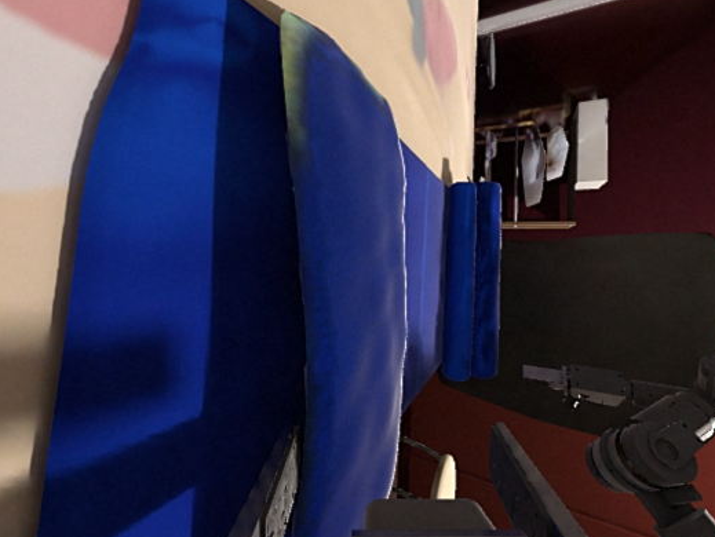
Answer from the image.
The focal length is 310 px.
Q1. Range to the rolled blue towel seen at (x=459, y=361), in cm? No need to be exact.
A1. 48 centimetres

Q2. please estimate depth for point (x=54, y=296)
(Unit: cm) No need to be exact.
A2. 9 centimetres

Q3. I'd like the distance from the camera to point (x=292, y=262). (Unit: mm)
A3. 173 millimetres

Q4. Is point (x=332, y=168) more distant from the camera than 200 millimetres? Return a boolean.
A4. false

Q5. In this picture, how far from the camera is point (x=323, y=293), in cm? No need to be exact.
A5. 14 centimetres

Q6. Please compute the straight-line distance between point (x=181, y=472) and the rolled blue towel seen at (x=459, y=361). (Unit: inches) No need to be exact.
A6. 17 inches

